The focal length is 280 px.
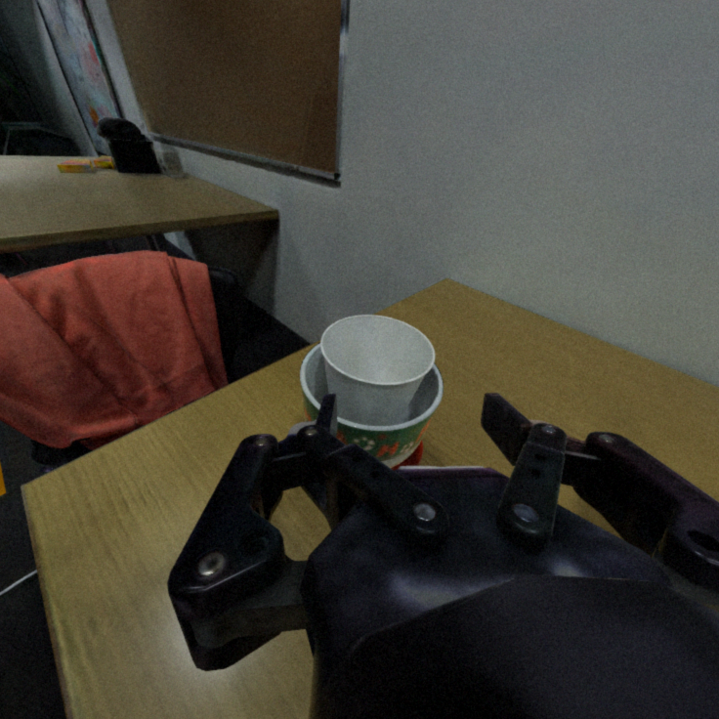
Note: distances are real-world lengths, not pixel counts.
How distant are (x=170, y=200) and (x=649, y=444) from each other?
5.441 feet

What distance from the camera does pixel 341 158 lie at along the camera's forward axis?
0.923m

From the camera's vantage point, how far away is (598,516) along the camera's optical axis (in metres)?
0.321

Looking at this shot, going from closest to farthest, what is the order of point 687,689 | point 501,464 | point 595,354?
point 687,689, point 501,464, point 595,354

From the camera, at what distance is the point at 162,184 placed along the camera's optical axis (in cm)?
141.0

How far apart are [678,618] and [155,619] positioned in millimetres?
334

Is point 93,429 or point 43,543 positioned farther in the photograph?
point 93,429

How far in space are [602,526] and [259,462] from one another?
1.352 ft

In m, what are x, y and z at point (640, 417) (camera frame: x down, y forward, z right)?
(0.096, 0.452, 0.465)

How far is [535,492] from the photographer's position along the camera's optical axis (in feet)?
0.244

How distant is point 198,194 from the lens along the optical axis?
4.315ft

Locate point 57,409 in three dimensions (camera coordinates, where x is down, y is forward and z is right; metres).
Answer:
(0.093, 0.511, -0.553)

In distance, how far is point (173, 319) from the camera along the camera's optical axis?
0.571 meters

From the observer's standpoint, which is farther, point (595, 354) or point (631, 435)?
point (595, 354)

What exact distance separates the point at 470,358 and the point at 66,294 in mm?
736

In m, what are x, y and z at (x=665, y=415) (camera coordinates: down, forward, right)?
(0.095, 0.461, 0.517)

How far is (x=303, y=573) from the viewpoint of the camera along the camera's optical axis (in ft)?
0.222

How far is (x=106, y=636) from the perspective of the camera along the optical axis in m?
0.215

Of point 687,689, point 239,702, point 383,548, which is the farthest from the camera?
point 239,702

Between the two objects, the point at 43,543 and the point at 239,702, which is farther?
the point at 43,543

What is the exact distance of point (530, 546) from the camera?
6.4 cm

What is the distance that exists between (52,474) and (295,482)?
1.228 ft

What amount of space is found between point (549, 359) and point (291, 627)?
636 millimetres
